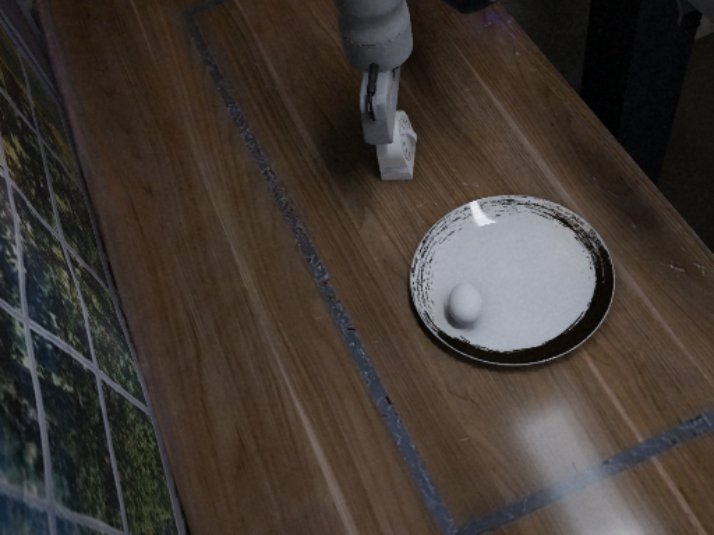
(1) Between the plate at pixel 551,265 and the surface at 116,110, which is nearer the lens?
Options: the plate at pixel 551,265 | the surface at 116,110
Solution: the plate at pixel 551,265
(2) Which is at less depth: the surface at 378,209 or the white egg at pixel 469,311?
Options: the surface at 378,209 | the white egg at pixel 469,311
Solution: the white egg at pixel 469,311
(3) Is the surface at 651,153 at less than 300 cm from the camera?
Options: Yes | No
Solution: Yes
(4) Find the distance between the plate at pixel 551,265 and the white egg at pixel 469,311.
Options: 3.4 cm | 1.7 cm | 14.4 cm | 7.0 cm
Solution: 14.4 cm
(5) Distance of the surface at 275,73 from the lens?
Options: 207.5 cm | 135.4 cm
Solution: 135.4 cm
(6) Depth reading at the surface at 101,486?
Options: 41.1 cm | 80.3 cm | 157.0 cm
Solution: 80.3 cm
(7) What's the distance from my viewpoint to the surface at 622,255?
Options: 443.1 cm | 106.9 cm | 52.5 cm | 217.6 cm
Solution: 106.9 cm
